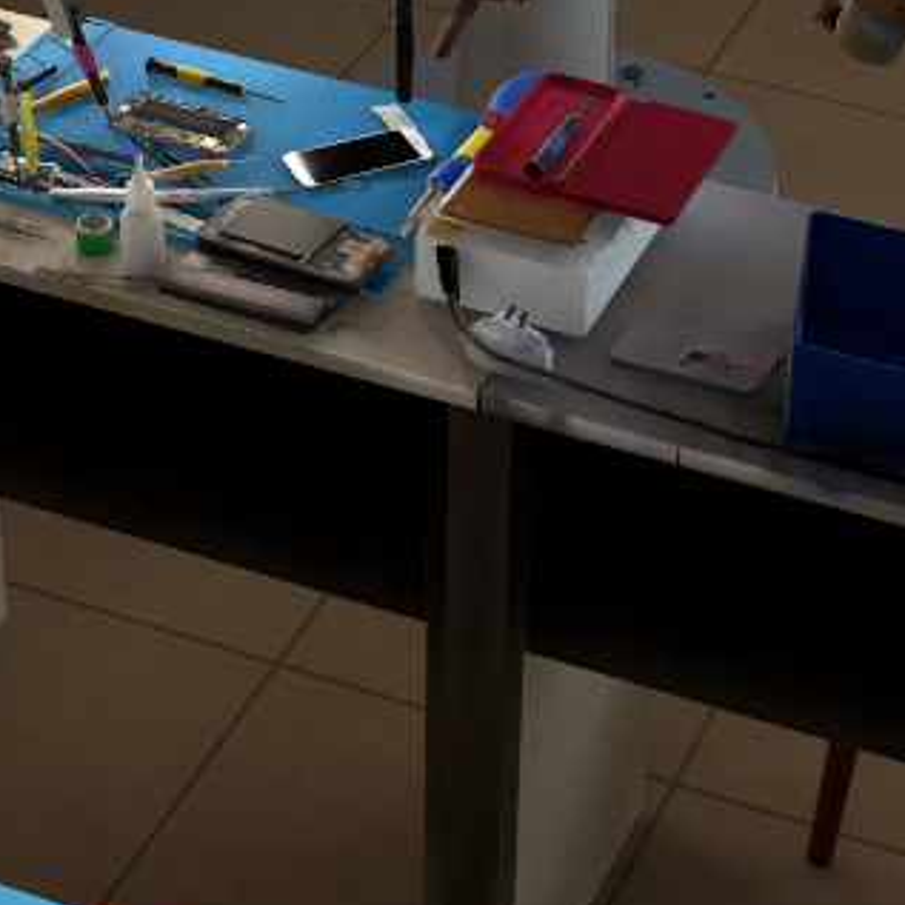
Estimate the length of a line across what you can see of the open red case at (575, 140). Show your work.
True span ≈ 20.3 cm
Opposite edges: (482, 117), (707, 173)
Span in pixels = √((707 − 482)² + (173 − 117)²) = 232 px
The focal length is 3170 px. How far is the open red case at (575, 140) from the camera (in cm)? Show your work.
Depth = focal length × true span / span in pixels = 3170 × 20.3 / 232 = 277.4 cm
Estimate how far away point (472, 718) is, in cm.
282.1
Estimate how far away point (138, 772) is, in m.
3.238
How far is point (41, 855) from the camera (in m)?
3.139
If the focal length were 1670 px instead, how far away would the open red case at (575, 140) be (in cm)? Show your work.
Depth = focal length × true span / span in pixels = 1670 × 20.3 / 232 = 146.1 cm
